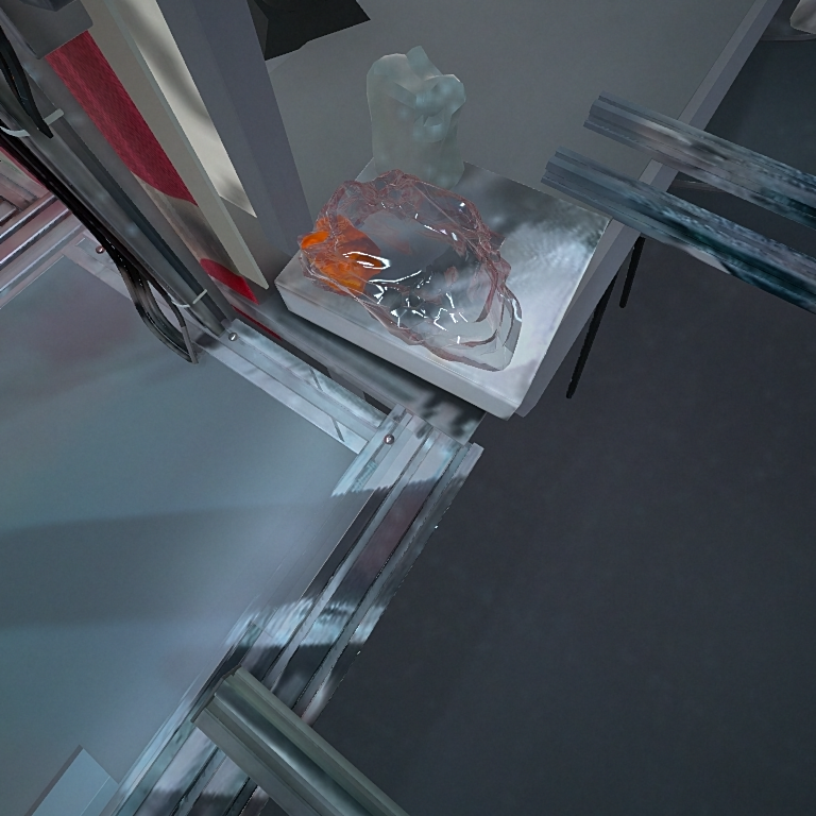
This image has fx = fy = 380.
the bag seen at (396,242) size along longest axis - 18.4 cm
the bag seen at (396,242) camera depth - 28.4 cm
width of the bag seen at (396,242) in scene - 12.1 cm
